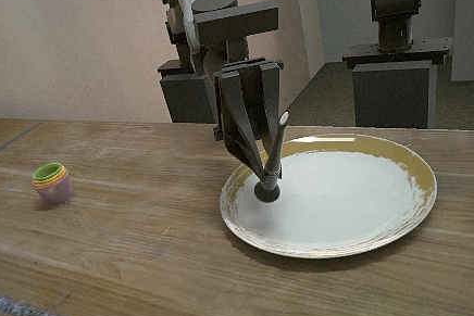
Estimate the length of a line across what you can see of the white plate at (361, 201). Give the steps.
True span ≈ 25.8 cm
Edges: (220, 196), (435, 196)
Apparent span = 435 - 220 = 215 px
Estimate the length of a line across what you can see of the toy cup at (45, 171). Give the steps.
True span ≈ 5.0 cm
Edges: (32, 179), (61, 164)
Apparent span = sqrt((61 - 32)^2 + (179 - 164)^2) = 33 px
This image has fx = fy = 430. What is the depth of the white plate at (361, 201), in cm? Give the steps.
Distance from the camera = focal length * true span / apparent span = 430 * 25.8 / 215 = 51.6 cm
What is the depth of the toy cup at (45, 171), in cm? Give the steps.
Distance from the camera = focal length * true span / apparent span = 430 * 5.0 / 33 = 65.2 cm
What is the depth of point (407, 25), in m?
0.82
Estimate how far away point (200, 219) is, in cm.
57.4
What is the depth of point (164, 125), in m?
0.87
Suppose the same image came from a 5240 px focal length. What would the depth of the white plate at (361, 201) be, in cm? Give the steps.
Distance from the camera = focal length * true span / apparent span = 5240 * 25.8 / 215 = 628.8 cm
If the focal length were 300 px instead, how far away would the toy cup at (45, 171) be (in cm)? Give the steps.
Distance from the camera = focal length * true span / apparent span = 300 * 5.0 / 33 = 45.5 cm
